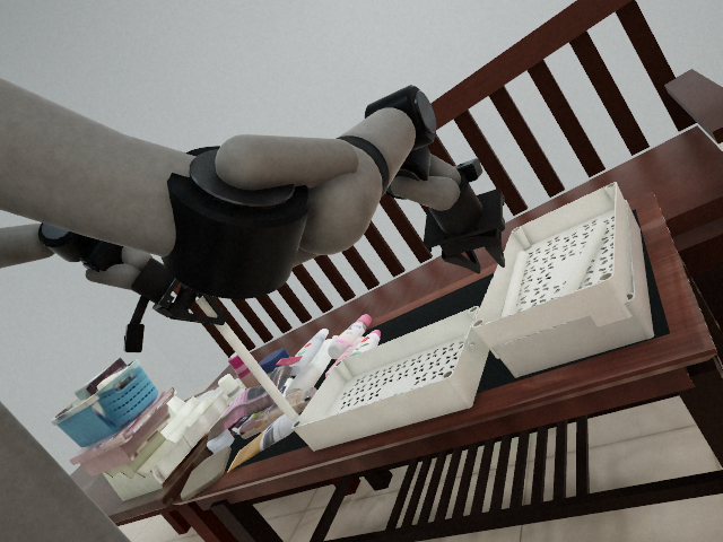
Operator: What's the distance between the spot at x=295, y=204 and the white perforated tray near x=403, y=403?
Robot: Around 48.8 cm
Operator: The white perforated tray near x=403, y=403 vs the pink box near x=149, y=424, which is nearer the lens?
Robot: The white perforated tray
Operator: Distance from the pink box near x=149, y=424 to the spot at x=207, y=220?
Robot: Around 101.6 cm
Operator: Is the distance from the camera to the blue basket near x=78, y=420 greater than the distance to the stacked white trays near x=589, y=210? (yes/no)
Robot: Yes
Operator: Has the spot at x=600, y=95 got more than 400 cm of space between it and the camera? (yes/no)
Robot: No
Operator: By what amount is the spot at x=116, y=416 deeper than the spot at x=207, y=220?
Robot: Around 79.4 cm
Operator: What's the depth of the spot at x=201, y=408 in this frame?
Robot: Around 129.6 cm
